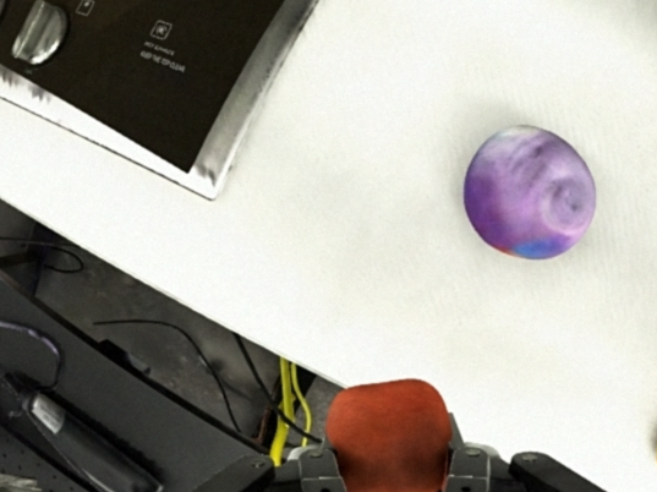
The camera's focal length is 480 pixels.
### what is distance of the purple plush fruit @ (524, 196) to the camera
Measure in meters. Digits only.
0.195

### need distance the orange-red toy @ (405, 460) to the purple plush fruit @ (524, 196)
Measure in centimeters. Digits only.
12.1

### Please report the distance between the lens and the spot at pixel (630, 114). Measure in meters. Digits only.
0.244

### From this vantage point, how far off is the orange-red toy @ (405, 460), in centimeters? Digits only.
14.1

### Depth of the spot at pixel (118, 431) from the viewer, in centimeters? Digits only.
44.7

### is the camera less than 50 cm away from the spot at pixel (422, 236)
Yep.

